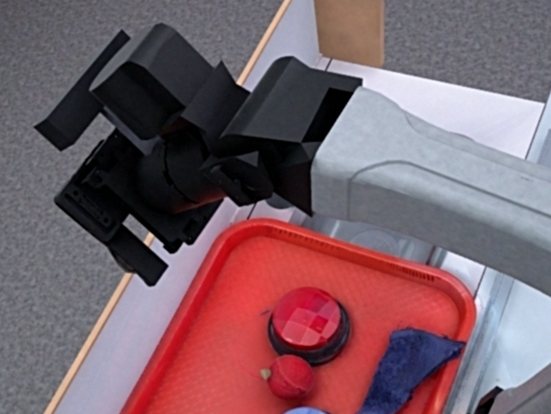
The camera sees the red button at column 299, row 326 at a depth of 95.9 cm.
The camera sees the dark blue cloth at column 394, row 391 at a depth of 92.9 cm.
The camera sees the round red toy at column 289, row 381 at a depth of 91.8 cm.
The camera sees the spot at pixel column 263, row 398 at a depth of 95.5 cm.
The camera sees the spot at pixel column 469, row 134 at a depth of 113.7 cm.
